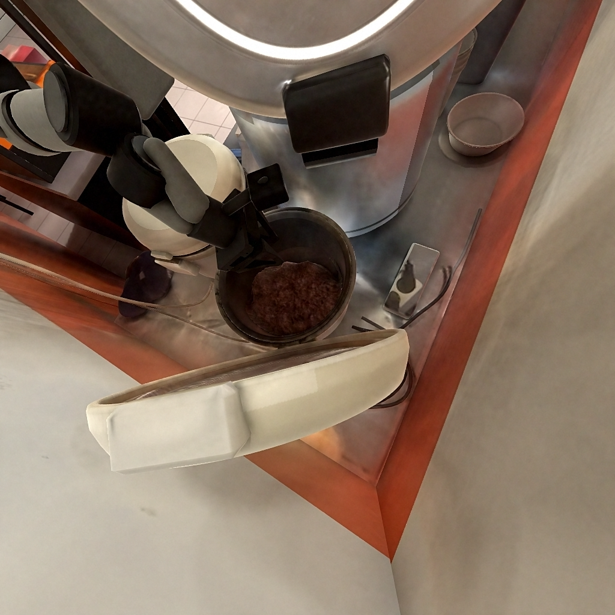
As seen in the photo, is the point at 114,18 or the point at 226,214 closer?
the point at 114,18

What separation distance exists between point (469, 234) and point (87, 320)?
977 mm

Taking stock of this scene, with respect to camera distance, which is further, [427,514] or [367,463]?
[367,463]

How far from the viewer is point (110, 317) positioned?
694 mm

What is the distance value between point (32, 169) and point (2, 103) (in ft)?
2.51

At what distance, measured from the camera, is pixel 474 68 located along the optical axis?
601 mm

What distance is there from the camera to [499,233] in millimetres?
400

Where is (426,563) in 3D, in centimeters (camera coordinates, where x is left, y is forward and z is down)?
(-11.8, 22.5, 25.4)

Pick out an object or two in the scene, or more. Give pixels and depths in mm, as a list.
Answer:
- small round bowl [483, 125]: 594 mm
- cream-white curved lid [234, 398]: 91 mm
- power strip [417, 270]: 508 mm

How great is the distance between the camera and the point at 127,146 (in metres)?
0.22

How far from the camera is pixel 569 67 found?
1.377ft

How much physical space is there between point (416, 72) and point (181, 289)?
66.0 centimetres

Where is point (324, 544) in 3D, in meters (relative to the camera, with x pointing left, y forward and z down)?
(-0.019, 0.267, 0.279)

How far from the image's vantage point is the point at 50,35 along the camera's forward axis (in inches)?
21.74

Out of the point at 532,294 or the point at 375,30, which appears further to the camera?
the point at 532,294

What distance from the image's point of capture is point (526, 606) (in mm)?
131

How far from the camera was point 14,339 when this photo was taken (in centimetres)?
36.5

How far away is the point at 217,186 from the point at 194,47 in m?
0.22
